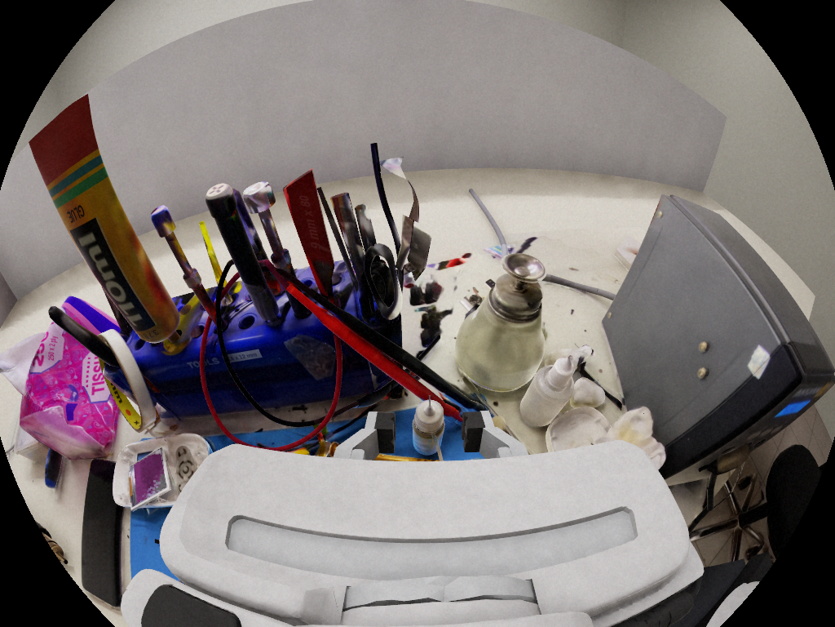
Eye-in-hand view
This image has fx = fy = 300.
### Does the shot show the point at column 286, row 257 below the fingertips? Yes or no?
no

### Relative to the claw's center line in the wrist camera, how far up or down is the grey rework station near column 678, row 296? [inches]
up: 2.7 inches

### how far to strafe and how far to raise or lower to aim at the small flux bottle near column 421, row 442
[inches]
left: 0.2 inches, down: 1.4 inches

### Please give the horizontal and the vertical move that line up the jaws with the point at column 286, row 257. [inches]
left: 3.2 inches, up: 3.5 inches

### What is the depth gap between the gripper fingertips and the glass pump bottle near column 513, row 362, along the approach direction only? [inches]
2.7 inches

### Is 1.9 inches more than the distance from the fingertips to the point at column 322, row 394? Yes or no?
no

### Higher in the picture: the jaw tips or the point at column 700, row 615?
the jaw tips

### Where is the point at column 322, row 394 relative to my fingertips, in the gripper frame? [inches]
left: 3.5 inches, down: 1.3 inches, forward: 2.8 inches

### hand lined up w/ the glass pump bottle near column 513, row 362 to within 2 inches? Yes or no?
no

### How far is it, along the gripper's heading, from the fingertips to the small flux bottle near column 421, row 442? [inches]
0.8 inches

